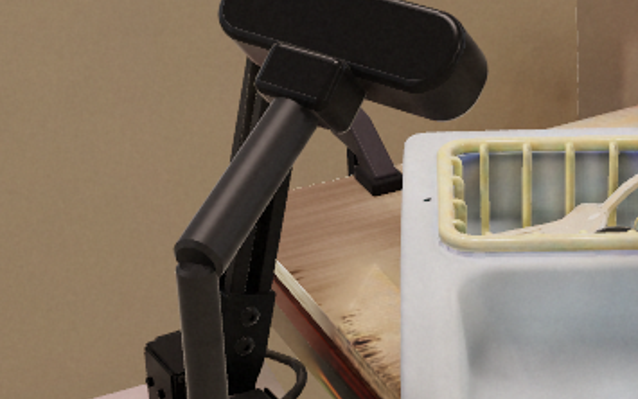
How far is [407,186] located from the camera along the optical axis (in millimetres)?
1032

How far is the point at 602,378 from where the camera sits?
0.953m

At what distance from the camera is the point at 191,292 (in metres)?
0.508

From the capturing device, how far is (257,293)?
2.532 ft

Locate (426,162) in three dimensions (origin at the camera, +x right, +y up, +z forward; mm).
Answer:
(63, 22, 1057)

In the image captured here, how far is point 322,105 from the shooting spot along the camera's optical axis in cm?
54.2

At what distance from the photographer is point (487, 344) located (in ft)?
3.168

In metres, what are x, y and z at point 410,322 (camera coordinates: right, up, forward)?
(0.046, -0.061, 0.901)

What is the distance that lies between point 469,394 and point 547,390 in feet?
0.149

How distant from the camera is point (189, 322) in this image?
0.514m

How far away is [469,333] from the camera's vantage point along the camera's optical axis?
956 mm

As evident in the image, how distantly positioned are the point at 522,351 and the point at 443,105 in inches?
17.30

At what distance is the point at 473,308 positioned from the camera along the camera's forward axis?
0.954 metres

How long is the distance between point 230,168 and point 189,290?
0.137 feet

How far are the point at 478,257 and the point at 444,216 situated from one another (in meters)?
0.037

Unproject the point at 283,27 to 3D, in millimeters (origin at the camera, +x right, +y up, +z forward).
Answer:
(-11, 54, 565)
